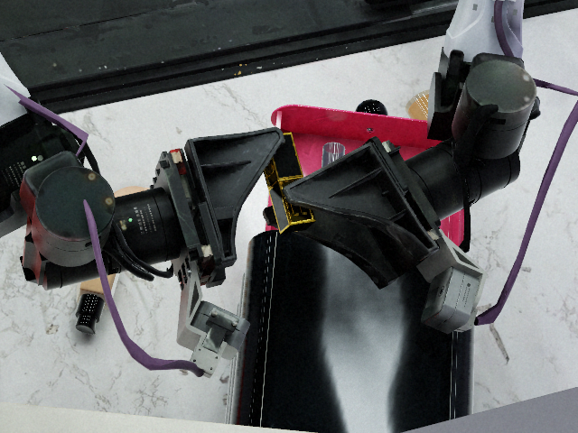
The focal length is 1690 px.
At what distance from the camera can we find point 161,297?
159.0 centimetres

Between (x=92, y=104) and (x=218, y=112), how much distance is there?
0.416 feet

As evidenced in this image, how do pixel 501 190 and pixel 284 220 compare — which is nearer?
pixel 284 220

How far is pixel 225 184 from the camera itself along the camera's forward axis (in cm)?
129.3

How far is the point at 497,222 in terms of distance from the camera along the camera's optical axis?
1669mm

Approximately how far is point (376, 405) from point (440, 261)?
0.128 metres

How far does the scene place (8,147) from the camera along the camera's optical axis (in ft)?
4.124

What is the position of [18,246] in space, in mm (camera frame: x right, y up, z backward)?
(-256, -29, -1599)

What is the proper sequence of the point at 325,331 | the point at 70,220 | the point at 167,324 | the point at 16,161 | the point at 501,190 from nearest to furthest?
the point at 70,220 < the point at 16,161 < the point at 325,331 < the point at 167,324 < the point at 501,190

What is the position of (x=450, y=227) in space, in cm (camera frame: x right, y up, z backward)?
(14.3, -1.0, -150.0)

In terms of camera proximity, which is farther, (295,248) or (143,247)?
(295,248)

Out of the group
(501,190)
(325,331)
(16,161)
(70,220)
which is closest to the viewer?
(70,220)

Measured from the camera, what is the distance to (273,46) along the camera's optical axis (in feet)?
5.756

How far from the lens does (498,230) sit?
1.664m

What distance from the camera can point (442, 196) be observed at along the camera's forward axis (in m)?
1.344

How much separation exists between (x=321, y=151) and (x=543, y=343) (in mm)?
290

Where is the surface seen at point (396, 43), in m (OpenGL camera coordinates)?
(0.113, 0.182, -1.775)

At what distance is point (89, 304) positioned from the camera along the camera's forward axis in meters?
1.547

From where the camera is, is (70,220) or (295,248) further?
(295,248)

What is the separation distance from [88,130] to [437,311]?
503 millimetres

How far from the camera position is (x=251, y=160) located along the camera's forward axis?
1.304 metres

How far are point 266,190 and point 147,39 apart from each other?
0.692 ft

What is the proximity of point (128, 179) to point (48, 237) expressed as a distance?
466 mm
